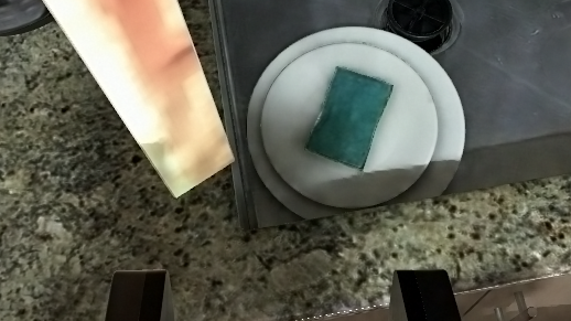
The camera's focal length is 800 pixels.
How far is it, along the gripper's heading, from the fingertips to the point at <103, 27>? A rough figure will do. 0.03 m
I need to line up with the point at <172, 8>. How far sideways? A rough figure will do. 0.02 m to the left
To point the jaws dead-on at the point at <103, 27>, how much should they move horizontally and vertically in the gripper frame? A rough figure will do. 0.03 m to the left, 0.04 m up
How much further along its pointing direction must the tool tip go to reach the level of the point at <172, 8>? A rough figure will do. 0.04 m
